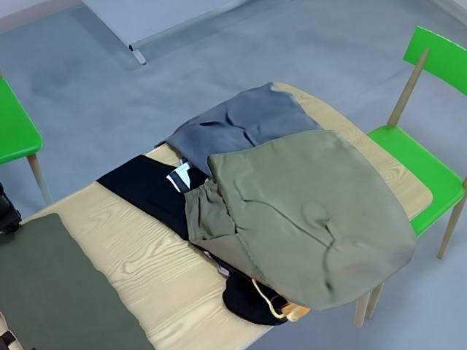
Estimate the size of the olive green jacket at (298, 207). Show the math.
Real size ≈ 54.8 cm
Edges: (210, 154), (399, 269)
Size in pixels = √((399 − 210)² + (269 − 154)²) = 221 px
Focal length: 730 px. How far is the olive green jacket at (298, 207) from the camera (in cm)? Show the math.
Distance = focal length × real size ÷ size in pixels = 730 × 54.8 ÷ 221 = 181.0 cm
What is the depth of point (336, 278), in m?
1.667
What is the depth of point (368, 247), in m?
1.716
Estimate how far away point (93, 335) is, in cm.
161.6
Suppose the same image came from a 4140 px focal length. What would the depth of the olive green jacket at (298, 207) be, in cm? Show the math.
Distance = focal length × real size ÷ size in pixels = 4140 × 54.8 ÷ 221 = 1026.6 cm
